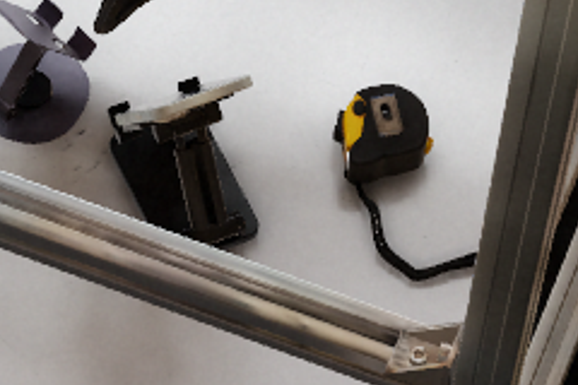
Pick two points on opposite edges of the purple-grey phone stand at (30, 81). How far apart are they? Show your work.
Real span ≈ 10.3 cm
Edges: (23, 143), (41, 0)
Span in pixels = √((41 - 23)² + (143 - 0)²) = 144 px
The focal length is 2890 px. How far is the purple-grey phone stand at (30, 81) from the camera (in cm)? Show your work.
Depth = focal length × real span / span in pixels = 2890 × 10.3 / 144 = 206.7 cm
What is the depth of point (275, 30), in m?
2.112
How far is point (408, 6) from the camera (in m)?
2.128
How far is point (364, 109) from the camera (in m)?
2.038
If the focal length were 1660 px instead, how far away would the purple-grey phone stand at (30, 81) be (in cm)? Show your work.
Depth = focal length × real span / span in pixels = 1660 × 10.3 / 144 = 118.7 cm
